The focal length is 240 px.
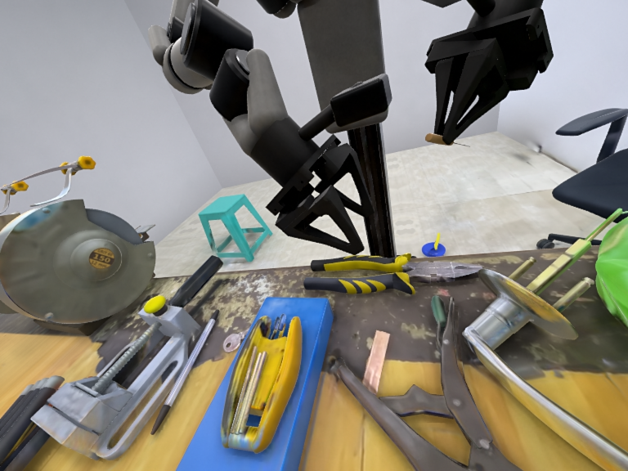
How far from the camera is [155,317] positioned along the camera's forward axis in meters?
0.286

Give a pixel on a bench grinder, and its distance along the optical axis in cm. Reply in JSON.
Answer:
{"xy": [105, 266], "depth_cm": 33.5}

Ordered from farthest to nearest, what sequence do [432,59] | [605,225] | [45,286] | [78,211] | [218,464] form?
[78,211]
[45,286]
[432,59]
[605,225]
[218,464]

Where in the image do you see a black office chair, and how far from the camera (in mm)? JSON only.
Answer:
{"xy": [595, 185], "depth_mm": 790}

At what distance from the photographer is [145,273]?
0.397 meters

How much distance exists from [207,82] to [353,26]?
0.378m

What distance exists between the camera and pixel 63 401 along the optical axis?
22.3 centimetres

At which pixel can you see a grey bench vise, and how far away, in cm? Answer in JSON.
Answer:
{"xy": [92, 413], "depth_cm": 20.9}

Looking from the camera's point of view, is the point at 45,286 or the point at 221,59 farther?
the point at 45,286

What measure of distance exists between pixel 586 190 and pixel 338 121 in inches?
42.18

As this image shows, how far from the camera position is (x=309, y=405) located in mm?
194

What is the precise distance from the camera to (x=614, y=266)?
0.531 ft

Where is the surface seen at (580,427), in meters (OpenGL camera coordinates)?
(0.145, -0.104, -0.128)

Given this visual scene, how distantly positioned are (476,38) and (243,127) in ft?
0.798

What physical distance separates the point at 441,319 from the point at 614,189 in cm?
101.4

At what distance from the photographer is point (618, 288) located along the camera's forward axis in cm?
15.3

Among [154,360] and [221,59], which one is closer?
[221,59]

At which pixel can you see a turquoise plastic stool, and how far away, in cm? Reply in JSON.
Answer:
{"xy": [217, 207], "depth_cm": 184.9}

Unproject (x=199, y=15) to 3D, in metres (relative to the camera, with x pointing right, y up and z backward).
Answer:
(-0.105, 0.203, -0.218)

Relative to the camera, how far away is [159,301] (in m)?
0.281

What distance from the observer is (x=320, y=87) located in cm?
58.8

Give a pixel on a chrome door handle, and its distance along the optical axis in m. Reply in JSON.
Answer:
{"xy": [481, 332], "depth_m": 0.189}

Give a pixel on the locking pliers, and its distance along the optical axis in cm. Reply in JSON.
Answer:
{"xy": [452, 405], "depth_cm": 16.5}
